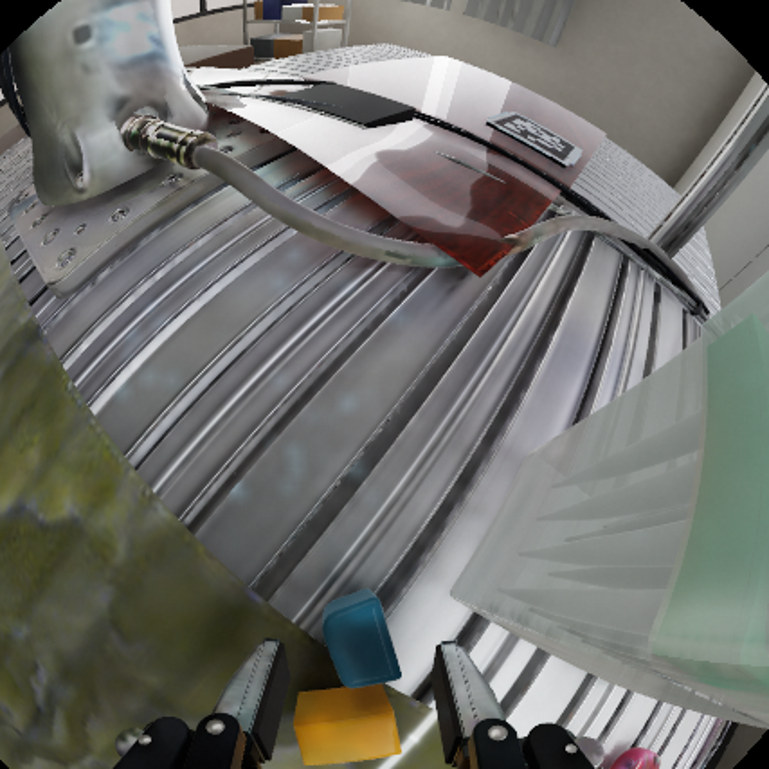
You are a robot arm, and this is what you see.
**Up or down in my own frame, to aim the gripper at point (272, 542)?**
up

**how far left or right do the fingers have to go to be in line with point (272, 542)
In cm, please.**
left 3.5

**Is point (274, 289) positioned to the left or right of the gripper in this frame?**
left

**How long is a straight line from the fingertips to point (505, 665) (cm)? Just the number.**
7.5

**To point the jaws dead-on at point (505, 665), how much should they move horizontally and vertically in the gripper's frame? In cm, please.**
right 6.2, then down 3.8

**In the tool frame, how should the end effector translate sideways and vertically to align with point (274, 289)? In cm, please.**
left 4.7, then up 12.8

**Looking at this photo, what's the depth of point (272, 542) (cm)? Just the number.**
12.9

